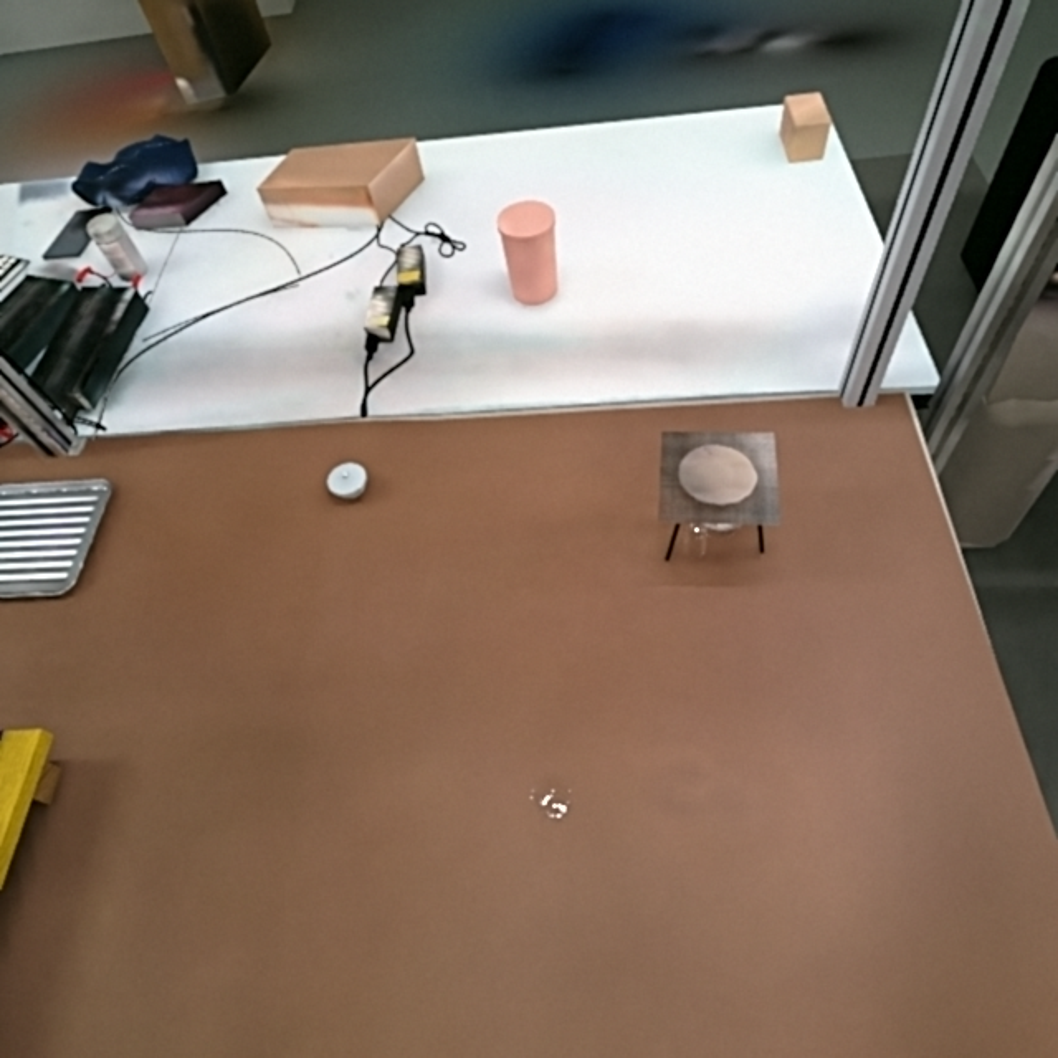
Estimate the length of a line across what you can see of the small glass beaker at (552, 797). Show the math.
Actual size ≈ 5.0 cm
Opposite edges: (542, 776), (564, 819)
Size in the image = √((564 - 542)² + (819 - 776)²) = 48 px
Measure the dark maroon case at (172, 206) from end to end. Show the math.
Actual size ≈ 15.7 cm
Opposite edges: (132, 212), (219, 200)
Size in the image = √((219 - 132)² + (212 - 200)²) = 88 px
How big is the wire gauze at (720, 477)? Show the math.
Actual size ≈ 12.5 cm
Opposite edges: (659, 476), (776, 479)
Size in the image = √((776 - 659)² + (479 - 476)²) = 117 px
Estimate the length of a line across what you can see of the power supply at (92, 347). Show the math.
Actual size ≈ 11.8 cm
Opposite edges: (57, 327), (120, 363)
Size in the image = √((120 - 57)² + (363 - 327)²) = 73 px
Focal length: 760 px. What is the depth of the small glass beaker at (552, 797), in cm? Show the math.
Depth = focal length × actual size / size in the image = 760 × 5.0 / 48 = 79.2 cm
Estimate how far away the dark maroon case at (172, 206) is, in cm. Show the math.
Depth = focal length × actual size / size in the image = 760 × 15.7 / 88 = 135.6 cm
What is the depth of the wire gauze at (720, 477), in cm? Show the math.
Depth = focal length × actual size / size in the image = 760 × 12.5 / 117 = 81.2 cm
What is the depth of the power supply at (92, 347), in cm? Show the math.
Depth = focal length × actual size / size in the image = 760 × 11.8 / 73 = 122.8 cm
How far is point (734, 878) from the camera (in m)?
0.722
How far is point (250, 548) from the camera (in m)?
0.998
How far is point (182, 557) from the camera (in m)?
1.002
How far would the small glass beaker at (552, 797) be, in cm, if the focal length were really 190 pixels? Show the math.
Depth = focal length × actual size / size in the image = 190 × 5.0 / 48 = 19.8 cm
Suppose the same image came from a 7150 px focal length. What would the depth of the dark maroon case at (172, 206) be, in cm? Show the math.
Depth = focal length × actual size / size in the image = 7150 × 15.7 / 88 = 1275.6 cm
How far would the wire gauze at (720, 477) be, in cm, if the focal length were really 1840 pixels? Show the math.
Depth = focal length × actual size / size in the image = 1840 × 12.5 / 117 = 196.6 cm
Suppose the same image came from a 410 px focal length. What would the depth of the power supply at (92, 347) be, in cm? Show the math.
Depth = focal length × actual size / size in the image = 410 × 11.8 / 73 = 66.3 cm
